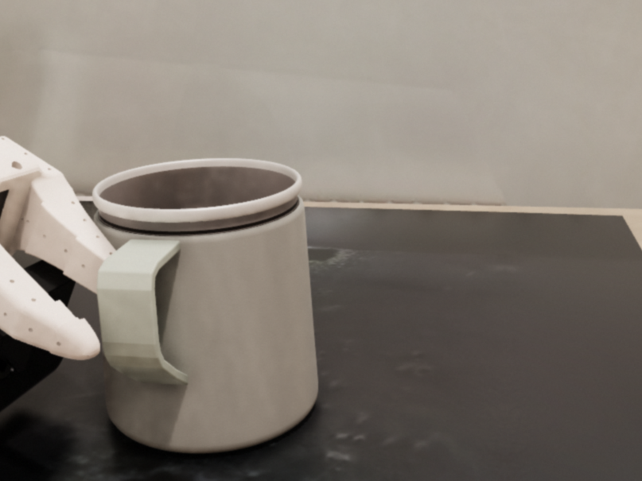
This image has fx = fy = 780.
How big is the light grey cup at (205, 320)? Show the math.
Real span: about 13.1 cm
Endpoints: (193, 159), (216, 452)
Apparent span = sqrt((216 - 193)^2 + (452 - 159)^2) = 294 px
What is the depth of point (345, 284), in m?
0.466
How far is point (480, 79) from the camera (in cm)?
59.5
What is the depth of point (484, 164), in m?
0.608
